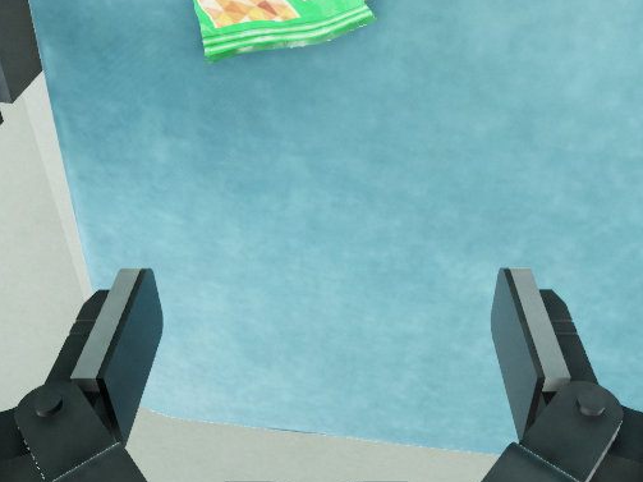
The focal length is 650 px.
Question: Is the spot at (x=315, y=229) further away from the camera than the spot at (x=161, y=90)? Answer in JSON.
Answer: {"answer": true}

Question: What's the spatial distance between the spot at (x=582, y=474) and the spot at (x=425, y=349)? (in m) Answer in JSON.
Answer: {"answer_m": 0.473}

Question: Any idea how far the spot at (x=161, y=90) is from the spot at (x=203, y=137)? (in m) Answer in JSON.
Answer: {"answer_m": 0.042}

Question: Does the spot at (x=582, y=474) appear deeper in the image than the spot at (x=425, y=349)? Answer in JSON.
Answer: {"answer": false}

